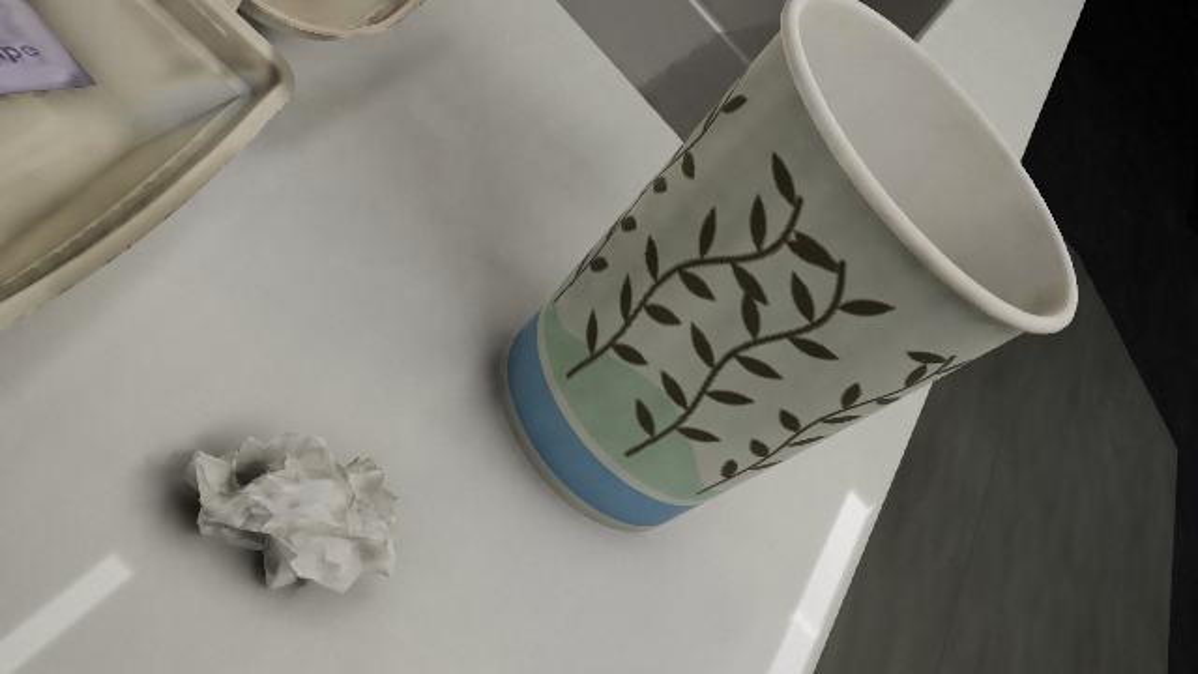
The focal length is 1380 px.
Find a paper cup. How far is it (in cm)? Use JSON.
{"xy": [620, 382], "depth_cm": 30.5}
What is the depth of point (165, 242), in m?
0.290
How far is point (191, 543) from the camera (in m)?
0.251
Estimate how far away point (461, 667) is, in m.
0.277
